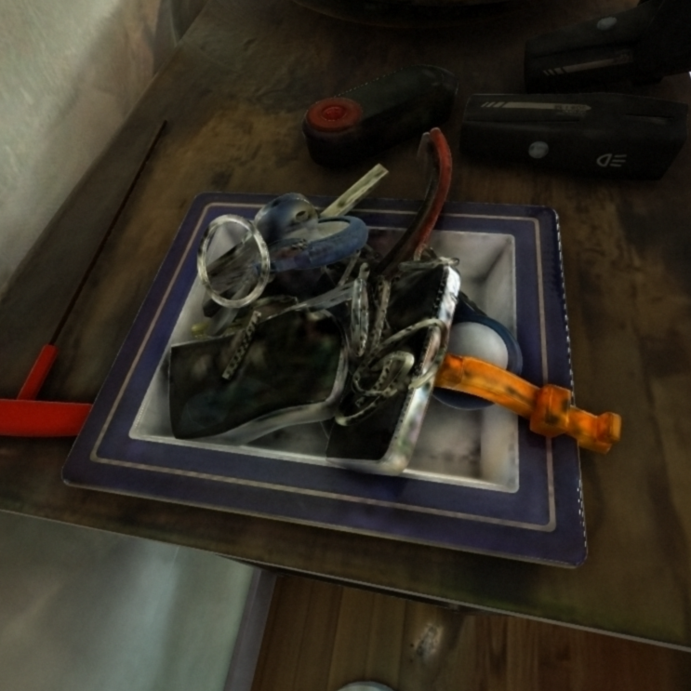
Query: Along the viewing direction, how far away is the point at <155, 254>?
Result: 0.232 m
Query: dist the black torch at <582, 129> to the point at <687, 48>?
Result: 0.083 m
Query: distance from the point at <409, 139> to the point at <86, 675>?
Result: 0.456 m
